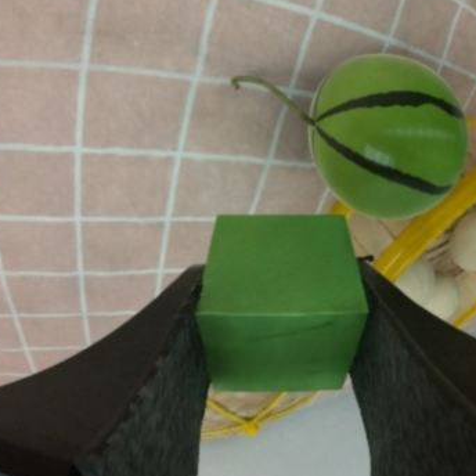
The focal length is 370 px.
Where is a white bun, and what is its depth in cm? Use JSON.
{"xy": [472, 251], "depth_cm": 23.9}
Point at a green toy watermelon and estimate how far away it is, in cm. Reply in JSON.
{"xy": [356, 137], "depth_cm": 13.1}
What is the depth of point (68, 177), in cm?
15.2
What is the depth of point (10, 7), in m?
0.10
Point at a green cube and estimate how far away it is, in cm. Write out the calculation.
Pixel: (259, 306)
Opposite edges: (197, 303), (366, 303)
Size in the image = 366 − 197 = 169 px
Actual size ≈ 3.3 cm
Distance from the camera = focal length × actual size / size in the image = 370 × 3.3 / 169 = 7.2 cm
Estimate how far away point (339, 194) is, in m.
0.15
